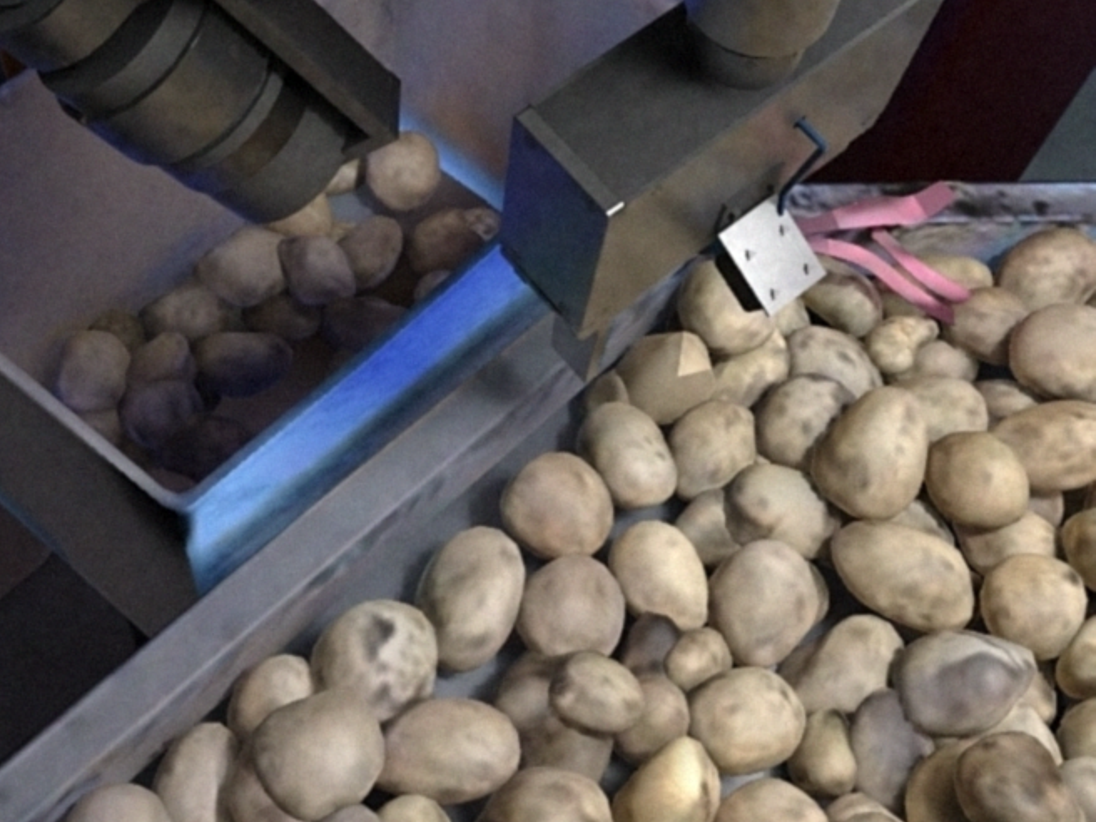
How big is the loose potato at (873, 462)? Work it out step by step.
True span ~ 5.5 cm
Opposite edges: (836, 504), (922, 409)
Span in the image = sqrt((922 - 836)**2 + (504 - 409)**2) = 128 px
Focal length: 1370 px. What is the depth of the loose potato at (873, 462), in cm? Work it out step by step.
Depth = focal length * true span / span in the image = 1370 * 5.5 / 128 = 58.9 cm
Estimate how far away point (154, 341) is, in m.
0.835
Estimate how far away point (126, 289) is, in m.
0.881
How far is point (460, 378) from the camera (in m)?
0.728
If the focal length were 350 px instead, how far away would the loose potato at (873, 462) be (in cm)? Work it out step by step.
Depth = focal length * true span / span in the image = 350 * 5.5 / 128 = 15.0 cm
